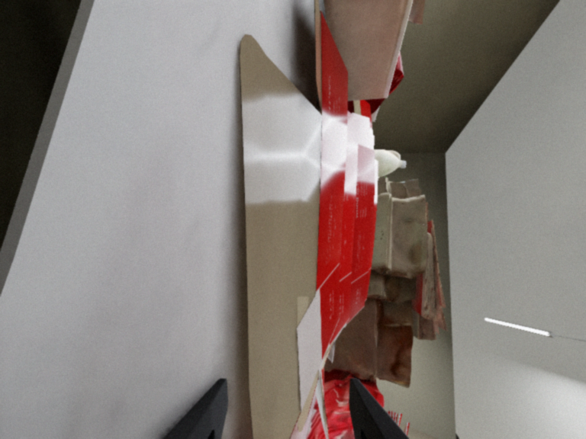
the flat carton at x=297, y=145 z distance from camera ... 13.3 cm.
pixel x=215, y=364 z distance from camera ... 8.2 cm.
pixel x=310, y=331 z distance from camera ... 17.5 cm.
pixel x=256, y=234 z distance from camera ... 9.4 cm.
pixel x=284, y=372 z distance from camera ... 13.4 cm.
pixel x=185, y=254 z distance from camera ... 6.2 cm.
